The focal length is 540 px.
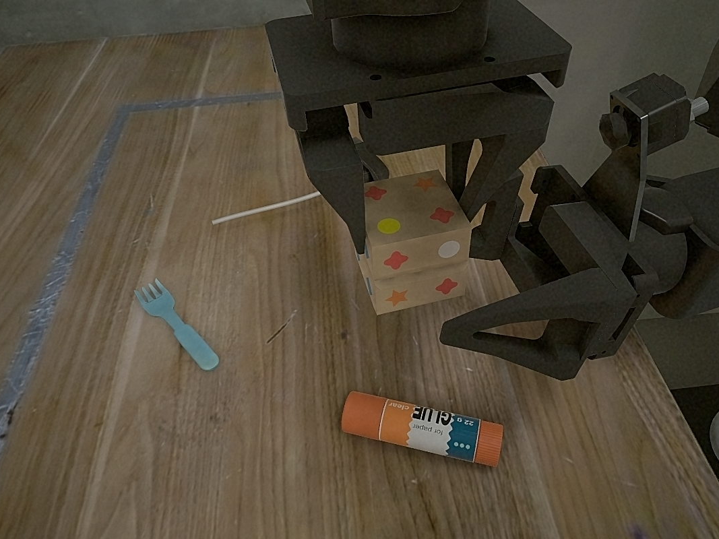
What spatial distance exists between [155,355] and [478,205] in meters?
0.290

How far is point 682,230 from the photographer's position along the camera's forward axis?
29.1cm

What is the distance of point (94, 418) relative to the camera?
15.15 inches

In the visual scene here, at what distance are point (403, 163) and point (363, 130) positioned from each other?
385 mm

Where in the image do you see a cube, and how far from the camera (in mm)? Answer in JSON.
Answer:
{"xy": [408, 240], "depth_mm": 242}

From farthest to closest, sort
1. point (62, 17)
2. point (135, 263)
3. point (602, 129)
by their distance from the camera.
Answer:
point (62, 17)
point (135, 263)
point (602, 129)

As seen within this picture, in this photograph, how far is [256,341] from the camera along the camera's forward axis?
0.423 m

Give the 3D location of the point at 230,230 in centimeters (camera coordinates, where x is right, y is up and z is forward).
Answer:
(-12.3, 3.7, 51.5)

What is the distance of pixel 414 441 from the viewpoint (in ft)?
1.110

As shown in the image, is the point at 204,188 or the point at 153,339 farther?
the point at 204,188

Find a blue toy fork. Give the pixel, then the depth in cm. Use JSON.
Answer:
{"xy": [195, 345], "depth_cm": 41.8}

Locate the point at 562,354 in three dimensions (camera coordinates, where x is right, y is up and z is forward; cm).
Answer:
(10.4, -4.4, 27.5)

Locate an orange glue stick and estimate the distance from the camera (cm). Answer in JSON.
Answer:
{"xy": [452, 438], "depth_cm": 33.2}

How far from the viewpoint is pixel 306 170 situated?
0.197 meters

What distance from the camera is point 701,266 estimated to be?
0.288 metres

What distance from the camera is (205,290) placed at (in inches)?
18.25

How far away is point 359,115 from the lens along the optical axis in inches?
7.80

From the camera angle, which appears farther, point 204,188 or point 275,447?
point 204,188

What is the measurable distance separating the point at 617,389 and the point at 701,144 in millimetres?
916

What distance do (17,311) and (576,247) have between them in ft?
1.449
